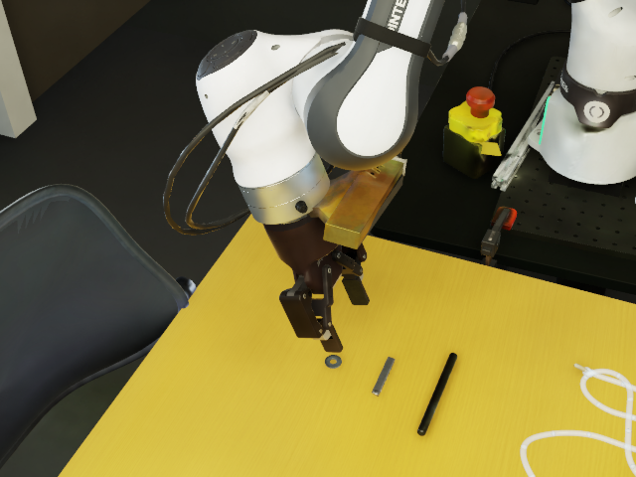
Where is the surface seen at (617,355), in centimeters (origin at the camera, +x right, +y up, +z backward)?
(35.6, -13.9, -109.8)

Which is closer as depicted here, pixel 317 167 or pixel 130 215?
pixel 317 167

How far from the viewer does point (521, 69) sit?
1563mm

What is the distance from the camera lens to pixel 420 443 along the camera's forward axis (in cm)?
101.7

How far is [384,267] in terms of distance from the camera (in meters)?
1.224

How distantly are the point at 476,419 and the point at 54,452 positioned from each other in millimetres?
1464

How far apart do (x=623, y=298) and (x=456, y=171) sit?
3.451 feet

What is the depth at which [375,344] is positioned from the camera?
1.126m

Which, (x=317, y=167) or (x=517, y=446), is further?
(x=517, y=446)

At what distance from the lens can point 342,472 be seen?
0.994 m

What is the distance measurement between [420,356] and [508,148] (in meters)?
0.435

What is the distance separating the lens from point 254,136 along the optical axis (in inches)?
34.42

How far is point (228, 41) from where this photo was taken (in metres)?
0.884

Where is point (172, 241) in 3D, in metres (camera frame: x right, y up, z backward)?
(-0.434, -0.010, -2.758)

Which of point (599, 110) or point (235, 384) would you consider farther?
point (599, 110)

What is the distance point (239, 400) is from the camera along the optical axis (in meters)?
1.071

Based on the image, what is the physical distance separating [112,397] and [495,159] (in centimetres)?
135.1
